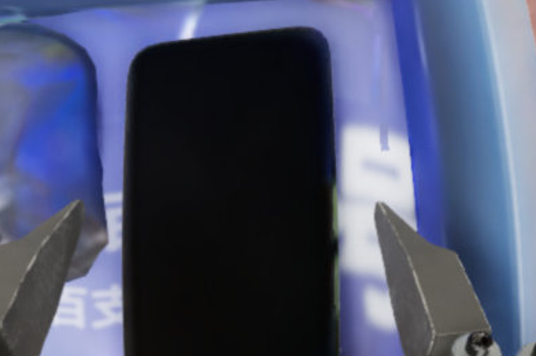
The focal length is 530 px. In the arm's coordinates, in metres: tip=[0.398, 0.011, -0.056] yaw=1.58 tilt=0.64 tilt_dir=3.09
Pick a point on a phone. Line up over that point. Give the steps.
Phone: pixel (222, 171)
Going straight down, the gripper lands at: (229, 200)
Offset right in the picture ≈ -0.003 m
Offset up in the picture ≈ 0.010 m
Picture right, in the arm's axes = (cos(yaw), sin(yaw)) = (cos(1.58), sin(1.58)) = (-0.009, 1.000)
Picture up, in the arm's axes = (-sin(yaw), cos(yaw)) = (-1.000, -0.009)
Move = offset right * picture right + offset up * picture up = -0.003 * (-0.009, 1.000) + 0.010 * (-1.000, -0.009) = (-0.010, -0.003) m
New position = tip + move = (0.398, 0.011) + (-0.010, -0.003) = (0.388, 0.008) m
Distance to move = sqrt((-0.010)^2 + (-0.003)^2) = 0.010 m
Lined up to begin with (within 0.02 m)? 0.010 < 0.02, so yes
